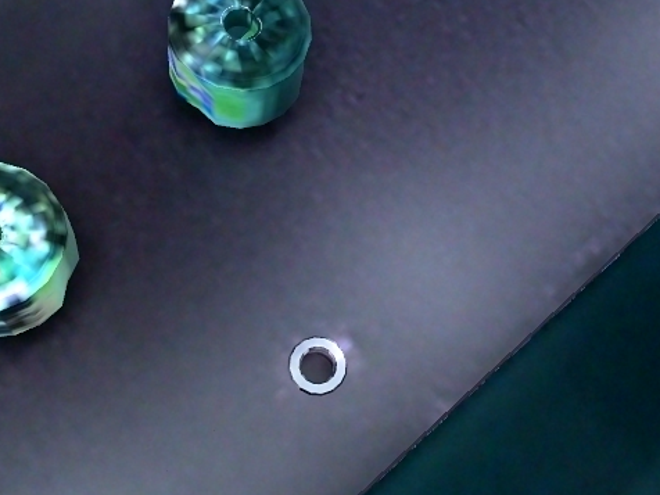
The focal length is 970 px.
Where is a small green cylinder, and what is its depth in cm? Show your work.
Position in the image: (230, 57)
Opposite edges: (168, 32), (303, 60)
Size in pixels = √((303 - 168)² + (60 - 32)²) = 138 px
Real size ≈ 1.8 cm
Distance from the camera = focal length · real size / size in pixels = 970 · 1.8 / 138 = 12.7 cm
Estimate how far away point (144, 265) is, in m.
0.13
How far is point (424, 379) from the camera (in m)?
0.13
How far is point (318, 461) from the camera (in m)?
0.13
